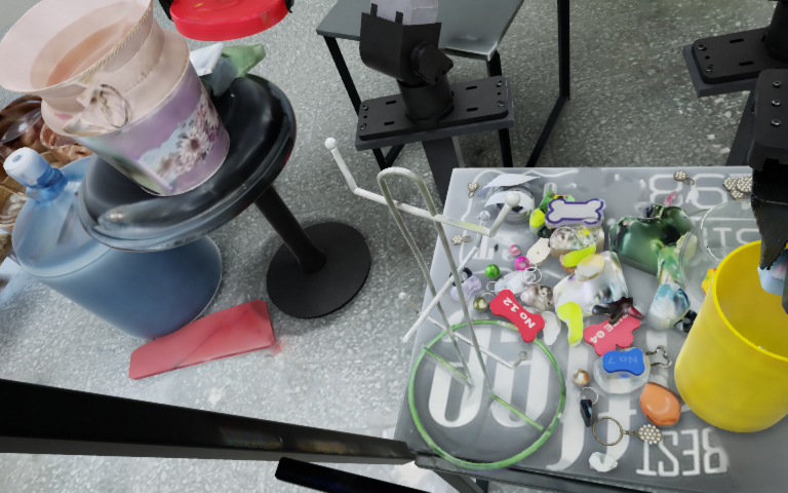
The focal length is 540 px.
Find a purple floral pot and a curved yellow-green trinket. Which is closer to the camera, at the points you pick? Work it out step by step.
Purple floral pot: at (170, 145), depth ≈ 61.1 cm
Curved yellow-green trinket: at (565, 311), depth ≈ 49.6 cm
Depths: 49.6 < 61.1
Closer to the camera: curved yellow-green trinket
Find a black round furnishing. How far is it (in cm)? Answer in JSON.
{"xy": [264, 124], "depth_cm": 72.6}
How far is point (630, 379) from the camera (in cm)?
45.9
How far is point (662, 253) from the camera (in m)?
0.489
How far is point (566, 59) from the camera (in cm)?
109.4
